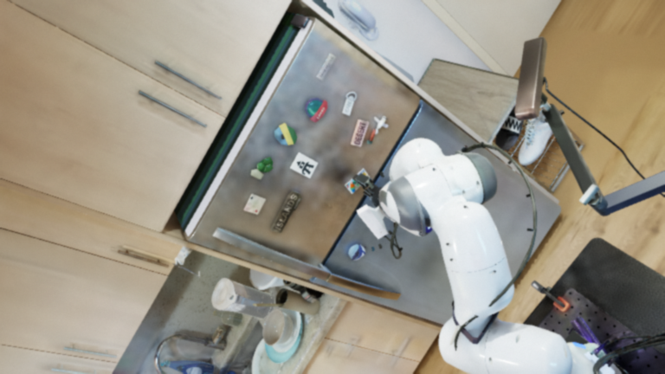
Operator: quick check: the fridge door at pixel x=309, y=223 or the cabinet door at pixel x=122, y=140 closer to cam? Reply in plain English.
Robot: Going with the cabinet door.
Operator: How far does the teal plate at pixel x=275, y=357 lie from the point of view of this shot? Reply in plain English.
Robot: The camera is 2.18 m from the teal plate at pixel x=275, y=357.
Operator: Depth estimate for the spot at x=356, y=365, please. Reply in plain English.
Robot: Looks like 2.29 m.
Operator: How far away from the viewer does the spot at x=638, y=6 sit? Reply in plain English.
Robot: 2.49 m or so.
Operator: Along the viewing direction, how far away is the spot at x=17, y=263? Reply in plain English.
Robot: That's 1.68 m.
